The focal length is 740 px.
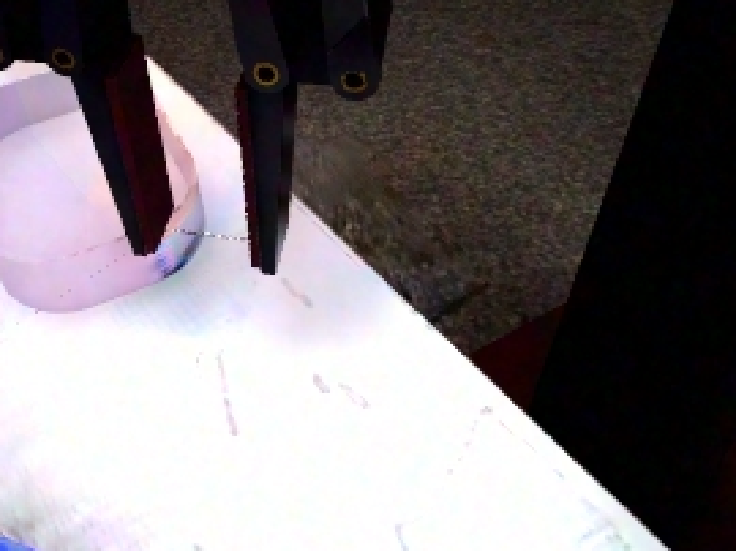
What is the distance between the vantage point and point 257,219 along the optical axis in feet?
0.68

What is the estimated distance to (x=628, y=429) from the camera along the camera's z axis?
0.86 meters

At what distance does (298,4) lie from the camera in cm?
17.0

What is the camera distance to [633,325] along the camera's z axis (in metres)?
0.77

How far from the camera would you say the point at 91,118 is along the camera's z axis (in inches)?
7.22

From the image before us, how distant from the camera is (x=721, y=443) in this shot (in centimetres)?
92.0

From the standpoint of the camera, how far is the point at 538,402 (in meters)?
0.98

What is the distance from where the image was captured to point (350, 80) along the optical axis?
163 mm

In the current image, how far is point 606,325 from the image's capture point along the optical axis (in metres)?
0.81
